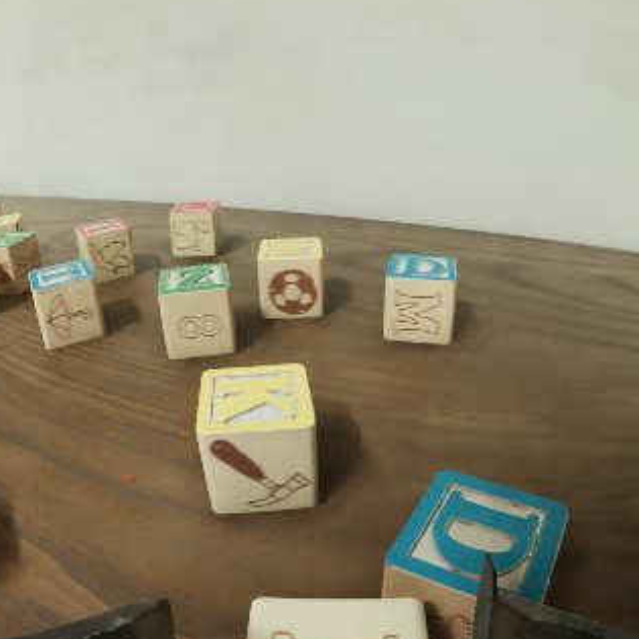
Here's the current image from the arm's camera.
Question: How far back from the lens is pixel (571, 485)? Tell me briefly.
Answer: Close to 13.8 cm.

Question: whether pixel (408, 514) is farther from the viewer than pixel (31, 205)
Answer yes or no.
Answer: no

Question: Estimate depth: pixel (459, 339). Tell me briefly.
Answer: Approximately 22.2 cm.

Question: Between pixel (485, 246) and pixel (589, 520), which is further from where the shot was taken? Tell me briefly.
Answer: That would be pixel (485, 246).

Question: Find the distance between pixel (315, 63) and the camera. Tell me briefly.
Answer: Roughly 35.8 cm from the viewpoint.

